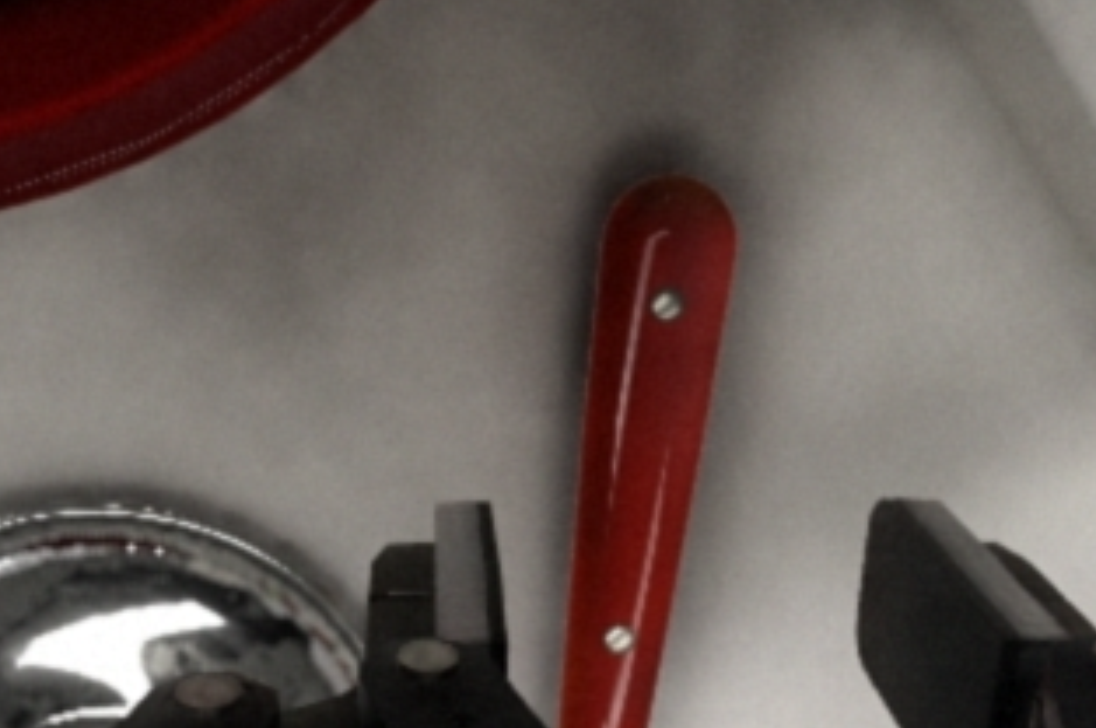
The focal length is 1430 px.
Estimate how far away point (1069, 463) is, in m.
0.216
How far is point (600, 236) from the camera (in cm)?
20.3
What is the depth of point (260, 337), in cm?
20.7
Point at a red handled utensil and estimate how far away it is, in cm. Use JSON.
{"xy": [642, 449], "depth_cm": 20.1}
